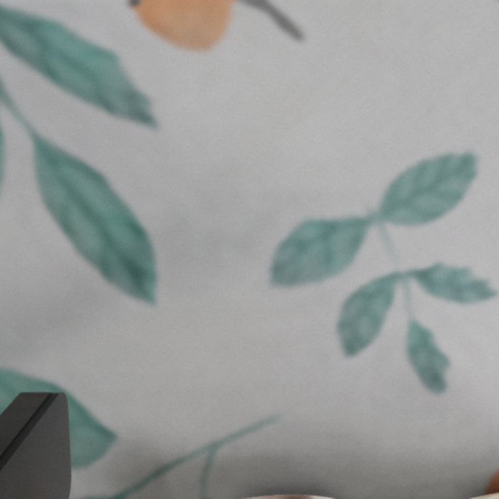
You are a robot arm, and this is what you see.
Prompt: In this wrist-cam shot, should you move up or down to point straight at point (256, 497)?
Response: Down.

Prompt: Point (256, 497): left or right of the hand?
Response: Left.

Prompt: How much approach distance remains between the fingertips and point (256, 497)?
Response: 3.7 centimeters.

